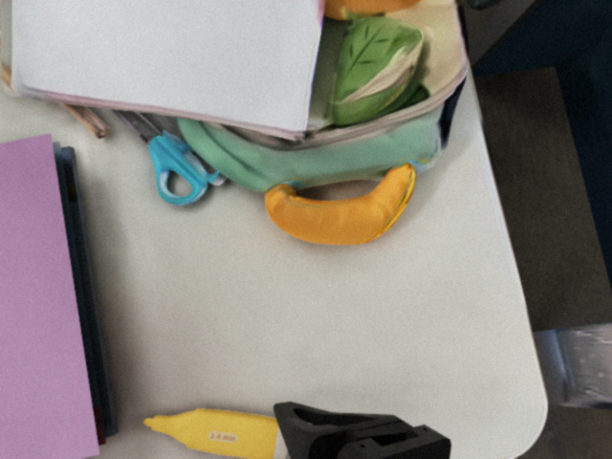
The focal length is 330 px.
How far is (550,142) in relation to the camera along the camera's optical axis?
1.033 metres

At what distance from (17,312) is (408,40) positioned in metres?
0.316

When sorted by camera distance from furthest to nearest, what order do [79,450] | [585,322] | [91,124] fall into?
1. [585,322]
2. [91,124]
3. [79,450]

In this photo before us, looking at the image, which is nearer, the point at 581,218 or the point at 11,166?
the point at 11,166

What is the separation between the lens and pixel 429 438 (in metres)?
0.154

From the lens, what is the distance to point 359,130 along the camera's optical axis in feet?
0.737

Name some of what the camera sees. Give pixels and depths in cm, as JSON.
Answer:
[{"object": "blue handled scissors", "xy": [163, 160], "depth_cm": 24.5}, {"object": "light brown pen", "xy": [85, 115], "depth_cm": 24.2}]

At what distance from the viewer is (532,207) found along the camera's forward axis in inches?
39.67

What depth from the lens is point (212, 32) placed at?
0.210 metres

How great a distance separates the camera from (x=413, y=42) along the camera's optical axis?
22.5cm

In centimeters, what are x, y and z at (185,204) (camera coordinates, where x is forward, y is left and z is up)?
(24.5, 8.9, 1.9)

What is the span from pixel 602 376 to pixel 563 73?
3.826ft

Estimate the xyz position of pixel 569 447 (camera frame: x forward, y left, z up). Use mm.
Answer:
(943, -777, -641)

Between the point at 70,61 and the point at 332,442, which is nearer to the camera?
the point at 332,442

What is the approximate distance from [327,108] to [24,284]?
0.765 ft

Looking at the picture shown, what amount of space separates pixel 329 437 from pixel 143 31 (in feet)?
0.856

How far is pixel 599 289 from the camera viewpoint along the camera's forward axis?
99.5 cm

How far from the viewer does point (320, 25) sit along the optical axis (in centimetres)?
21.0
